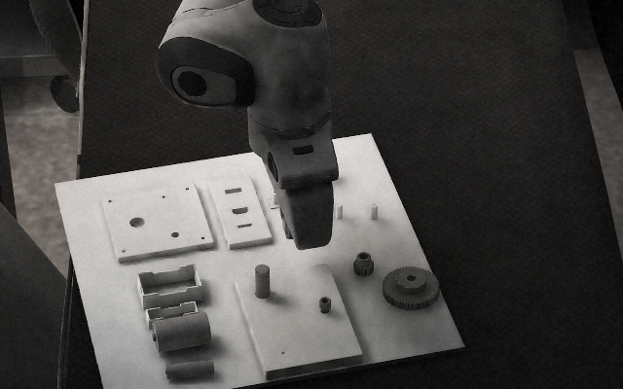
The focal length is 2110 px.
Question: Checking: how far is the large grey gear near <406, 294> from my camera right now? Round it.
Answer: 2.3 meters

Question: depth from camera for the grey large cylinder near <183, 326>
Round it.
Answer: 2.2 meters

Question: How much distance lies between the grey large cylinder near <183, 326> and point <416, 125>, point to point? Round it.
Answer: 0.5 meters

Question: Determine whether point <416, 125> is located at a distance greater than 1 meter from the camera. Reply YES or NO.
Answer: YES

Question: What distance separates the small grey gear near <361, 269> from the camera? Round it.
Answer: 2.3 meters

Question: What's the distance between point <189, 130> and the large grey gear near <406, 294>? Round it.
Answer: 0.4 meters

